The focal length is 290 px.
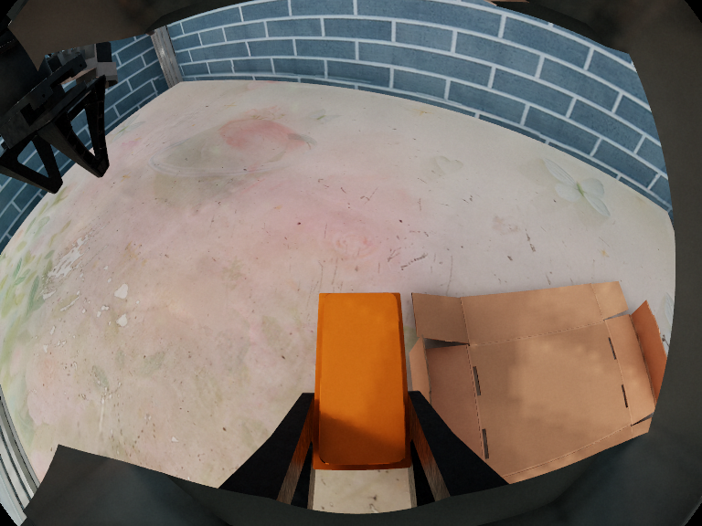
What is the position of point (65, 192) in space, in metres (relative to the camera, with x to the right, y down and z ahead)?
(-0.547, -0.136, 0.358)

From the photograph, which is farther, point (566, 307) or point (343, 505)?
point (566, 307)

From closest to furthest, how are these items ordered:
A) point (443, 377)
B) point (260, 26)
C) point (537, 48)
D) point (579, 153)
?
1. point (443, 377)
2. point (537, 48)
3. point (579, 153)
4. point (260, 26)

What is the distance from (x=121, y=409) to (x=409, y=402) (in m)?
0.241

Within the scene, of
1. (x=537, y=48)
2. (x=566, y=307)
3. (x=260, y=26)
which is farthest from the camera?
(x=260, y=26)

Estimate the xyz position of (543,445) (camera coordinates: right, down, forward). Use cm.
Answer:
(13.6, 12.9, 14.7)

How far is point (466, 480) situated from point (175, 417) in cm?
21.4

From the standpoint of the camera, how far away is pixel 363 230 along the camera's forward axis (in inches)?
10.32

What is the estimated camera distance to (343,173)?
1.013 ft

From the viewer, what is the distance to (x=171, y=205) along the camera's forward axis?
0.298 m

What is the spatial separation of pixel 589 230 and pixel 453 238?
179mm

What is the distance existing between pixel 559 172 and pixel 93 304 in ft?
1.927

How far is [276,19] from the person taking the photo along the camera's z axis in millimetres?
383

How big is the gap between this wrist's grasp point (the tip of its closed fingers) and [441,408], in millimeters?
108

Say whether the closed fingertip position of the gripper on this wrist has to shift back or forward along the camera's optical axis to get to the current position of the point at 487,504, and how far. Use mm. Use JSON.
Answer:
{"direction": "back", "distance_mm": 82}

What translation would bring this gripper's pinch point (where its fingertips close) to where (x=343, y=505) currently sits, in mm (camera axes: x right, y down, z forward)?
(-8, 105, 47)

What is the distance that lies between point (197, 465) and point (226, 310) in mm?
125

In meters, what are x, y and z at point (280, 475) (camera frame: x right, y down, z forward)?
(-0.015, 0.046, 0.050)

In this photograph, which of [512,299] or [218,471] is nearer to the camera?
[218,471]

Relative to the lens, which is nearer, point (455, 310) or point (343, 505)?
point (343, 505)

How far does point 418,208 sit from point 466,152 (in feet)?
0.415

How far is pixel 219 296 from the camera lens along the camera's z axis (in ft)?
0.754

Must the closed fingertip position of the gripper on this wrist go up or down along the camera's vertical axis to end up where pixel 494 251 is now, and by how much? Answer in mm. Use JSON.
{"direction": "up", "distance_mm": 60}

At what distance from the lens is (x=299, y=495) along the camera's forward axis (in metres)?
0.069

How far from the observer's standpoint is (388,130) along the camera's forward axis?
1.172ft

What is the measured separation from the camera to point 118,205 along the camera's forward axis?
0.311 m

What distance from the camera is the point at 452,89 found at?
372 millimetres
